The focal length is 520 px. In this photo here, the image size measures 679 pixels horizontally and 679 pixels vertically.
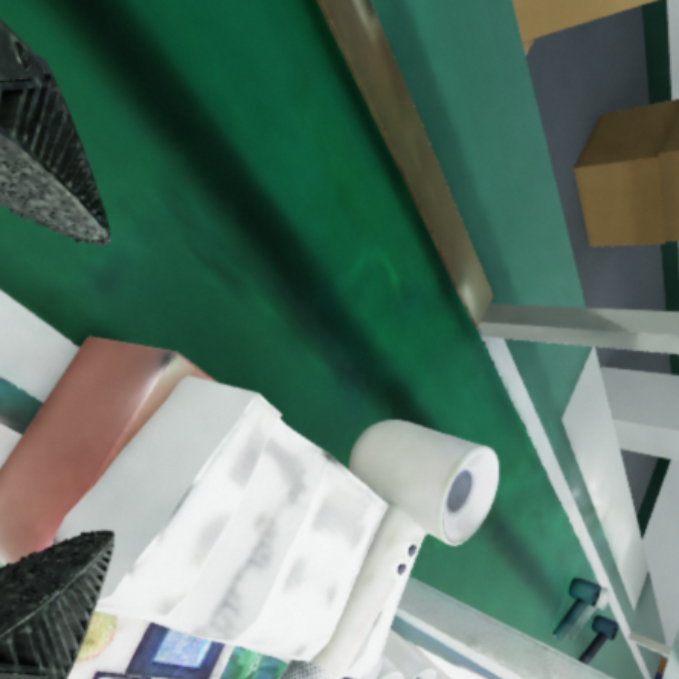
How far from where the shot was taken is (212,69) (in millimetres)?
487

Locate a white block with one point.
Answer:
(275,585)

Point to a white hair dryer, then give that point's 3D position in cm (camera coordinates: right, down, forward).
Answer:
(405, 467), at (4.9, 9.8, 37.6)

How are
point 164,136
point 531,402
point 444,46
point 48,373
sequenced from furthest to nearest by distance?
point 531,402 → point 444,46 → point 164,136 → point 48,373

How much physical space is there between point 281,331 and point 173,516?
1.109ft

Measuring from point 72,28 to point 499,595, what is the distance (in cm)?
119.9

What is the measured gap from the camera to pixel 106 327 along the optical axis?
1.392 ft

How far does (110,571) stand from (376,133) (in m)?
0.563

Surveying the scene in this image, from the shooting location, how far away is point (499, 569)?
108.2cm

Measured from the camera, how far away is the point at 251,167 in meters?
0.523

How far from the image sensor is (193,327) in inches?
19.06

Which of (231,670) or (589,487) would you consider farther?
(589,487)

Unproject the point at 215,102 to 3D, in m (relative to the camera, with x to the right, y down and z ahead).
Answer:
(-0.109, -0.200, 0.491)

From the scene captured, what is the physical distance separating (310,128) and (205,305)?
0.221 m

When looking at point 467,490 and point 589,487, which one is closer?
point 467,490

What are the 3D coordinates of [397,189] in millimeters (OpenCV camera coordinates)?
(71, -178, 690)

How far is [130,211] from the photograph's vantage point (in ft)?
1.434

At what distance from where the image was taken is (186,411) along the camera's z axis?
29.9cm

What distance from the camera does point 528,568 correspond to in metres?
1.213
